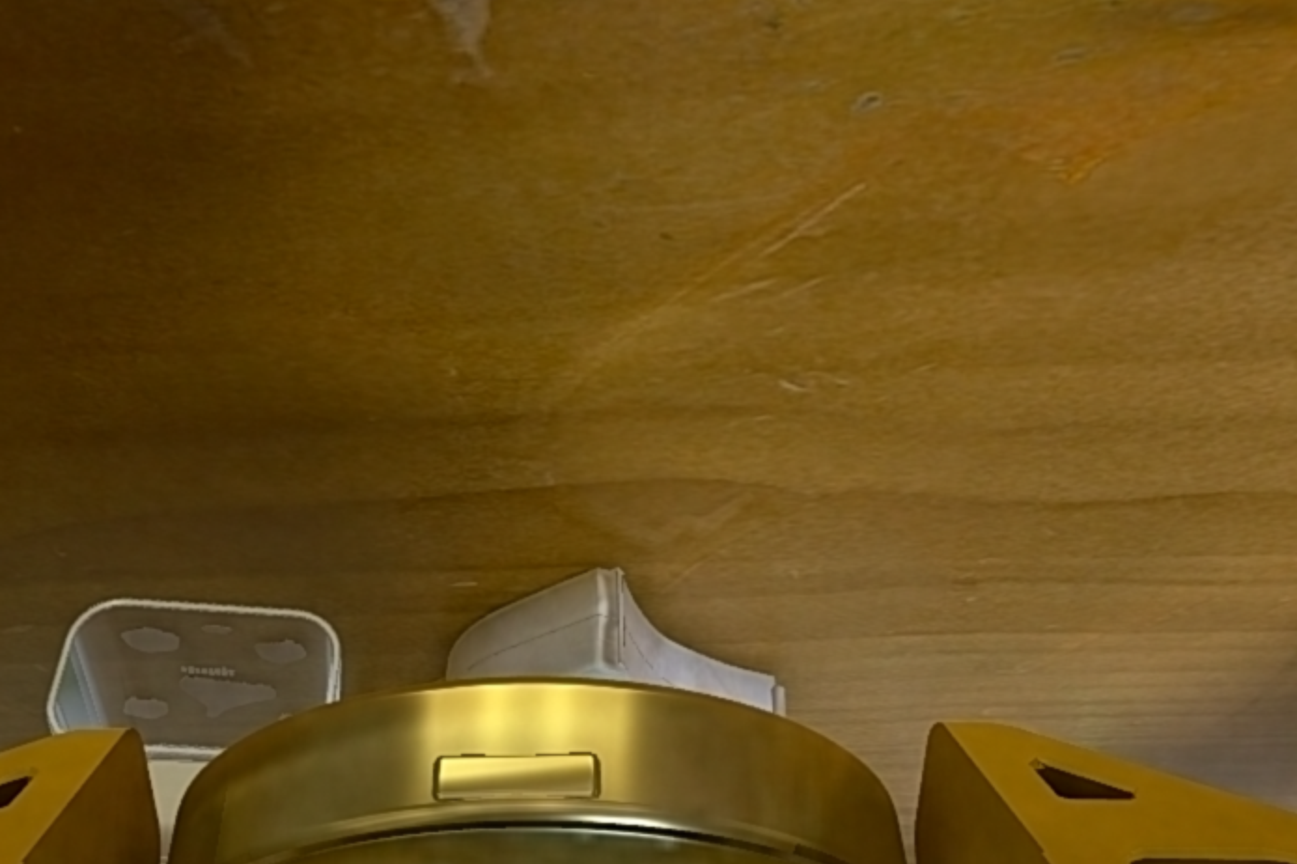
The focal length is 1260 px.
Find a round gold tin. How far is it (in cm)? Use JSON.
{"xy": [506, 807], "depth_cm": 7.3}
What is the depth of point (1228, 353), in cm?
18.5
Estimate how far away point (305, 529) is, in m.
0.220
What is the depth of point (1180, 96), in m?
0.153
